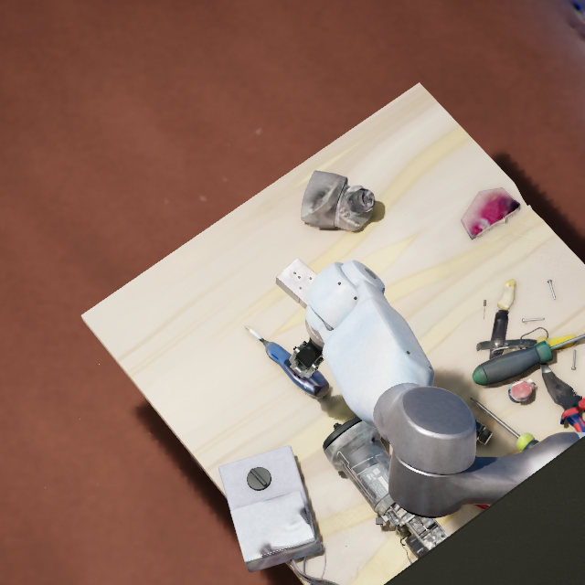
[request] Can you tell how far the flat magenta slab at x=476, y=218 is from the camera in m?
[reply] Approximately 3.14 m
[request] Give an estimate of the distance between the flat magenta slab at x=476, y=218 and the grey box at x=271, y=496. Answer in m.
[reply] Approximately 0.52 m
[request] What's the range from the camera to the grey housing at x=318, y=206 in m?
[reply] Approximately 3.12 m
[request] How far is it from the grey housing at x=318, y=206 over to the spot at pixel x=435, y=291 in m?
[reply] Approximately 0.21 m
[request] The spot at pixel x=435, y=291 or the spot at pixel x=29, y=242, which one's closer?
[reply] The spot at pixel x=435, y=291
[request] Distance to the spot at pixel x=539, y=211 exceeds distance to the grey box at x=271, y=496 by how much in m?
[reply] Approximately 0.77 m
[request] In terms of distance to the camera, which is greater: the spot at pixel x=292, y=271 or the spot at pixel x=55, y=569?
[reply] The spot at pixel x=55, y=569
